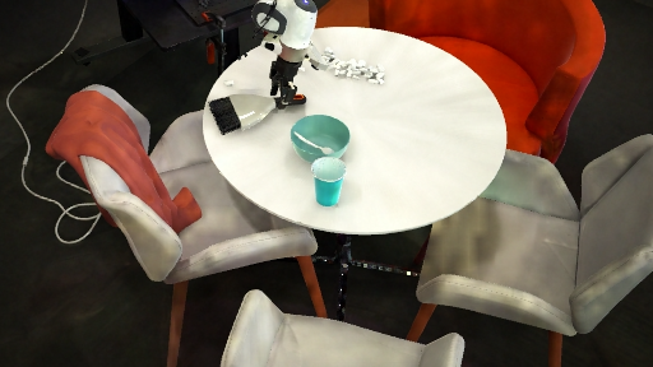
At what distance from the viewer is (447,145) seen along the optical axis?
288.3 centimetres

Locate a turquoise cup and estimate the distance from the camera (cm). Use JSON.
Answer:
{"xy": [327, 196], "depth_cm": 265.6}

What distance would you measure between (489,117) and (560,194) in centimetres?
35.3

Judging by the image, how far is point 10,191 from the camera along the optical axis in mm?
3689

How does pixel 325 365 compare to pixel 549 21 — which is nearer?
pixel 325 365

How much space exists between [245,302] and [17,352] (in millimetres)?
1002

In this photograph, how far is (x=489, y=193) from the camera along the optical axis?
3.125 metres

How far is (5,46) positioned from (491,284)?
260.0 cm

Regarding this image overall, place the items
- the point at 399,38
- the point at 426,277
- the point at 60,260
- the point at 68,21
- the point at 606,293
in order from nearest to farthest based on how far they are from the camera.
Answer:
the point at 606,293
the point at 426,277
the point at 399,38
the point at 60,260
the point at 68,21

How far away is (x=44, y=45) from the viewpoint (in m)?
4.310

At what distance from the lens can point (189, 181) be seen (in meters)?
3.123

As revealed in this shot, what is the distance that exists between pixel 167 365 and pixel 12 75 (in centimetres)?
170.5

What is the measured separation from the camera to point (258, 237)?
109.72 inches

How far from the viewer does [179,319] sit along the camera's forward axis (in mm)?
3014

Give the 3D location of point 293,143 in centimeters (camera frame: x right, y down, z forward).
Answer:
(-9.2, -11.3, 276.0)

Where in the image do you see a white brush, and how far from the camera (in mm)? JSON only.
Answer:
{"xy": [246, 108], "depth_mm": 2909}

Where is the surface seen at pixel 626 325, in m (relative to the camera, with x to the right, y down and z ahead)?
(1.036, 0.491, 3.381)

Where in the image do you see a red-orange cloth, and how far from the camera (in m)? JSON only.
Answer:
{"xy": [101, 129], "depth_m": 2.654}

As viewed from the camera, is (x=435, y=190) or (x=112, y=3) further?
(x=112, y=3)

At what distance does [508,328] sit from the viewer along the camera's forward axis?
10.994 ft
